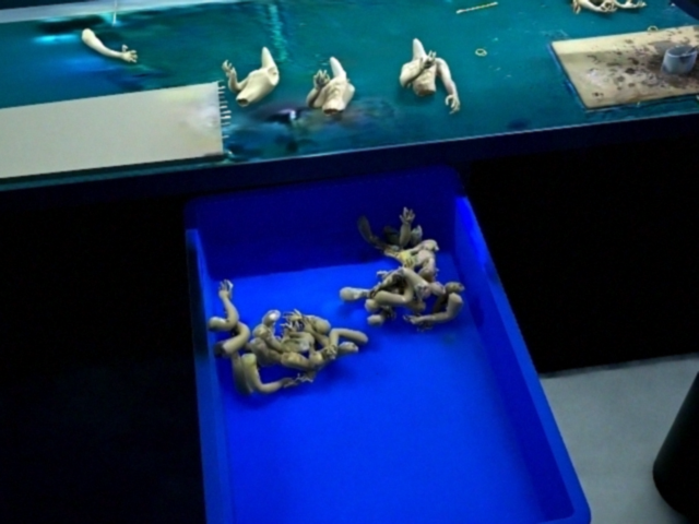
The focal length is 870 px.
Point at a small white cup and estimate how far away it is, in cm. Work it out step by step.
Pixel: (678, 62)
Edges: (664, 60), (695, 60)
Size in pixels = 695 - 664 = 31 px
Actual size ~ 4.6 cm
Depth = focal length * actual size / size in pixels = 870 * 4.6 / 31 = 129.1 cm
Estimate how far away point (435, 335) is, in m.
1.139
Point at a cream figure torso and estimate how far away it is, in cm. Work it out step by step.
Pixel: (342, 95)
Edges: (318, 108), (343, 71)
Size in pixels = sqrt((343 - 318)**2 + (108 - 71)**2) = 45 px
Actual size ~ 6.4 cm
Depth = focal length * actual size / size in pixels = 870 * 6.4 / 45 = 123.7 cm
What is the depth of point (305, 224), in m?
1.254
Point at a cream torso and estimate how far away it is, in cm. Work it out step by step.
Pixel: (247, 96)
Edges: (228, 85), (277, 69)
Size in pixels = sqrt((277 - 228)**2 + (85 - 69)**2) = 52 px
Actual size ~ 7.2 cm
Depth = focal length * actual size / size in pixels = 870 * 7.2 / 52 = 120.5 cm
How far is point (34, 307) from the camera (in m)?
1.865
